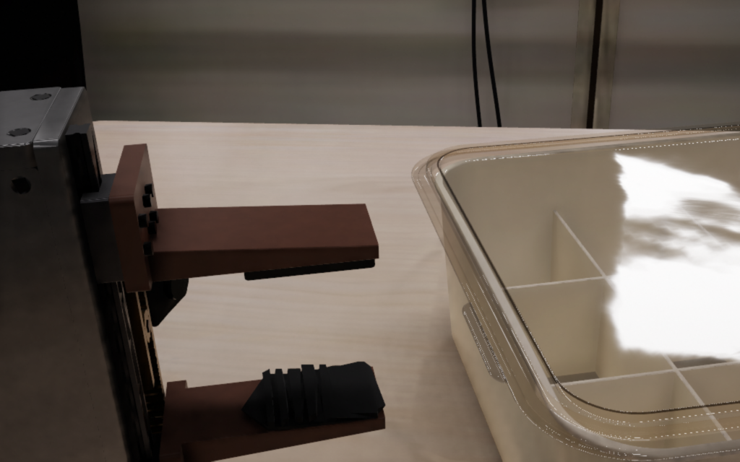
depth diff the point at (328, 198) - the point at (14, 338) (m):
0.32
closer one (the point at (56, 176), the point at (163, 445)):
point at (56, 176)
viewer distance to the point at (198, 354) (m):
0.40
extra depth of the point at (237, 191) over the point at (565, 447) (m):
0.32
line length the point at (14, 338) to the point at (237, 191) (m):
0.34
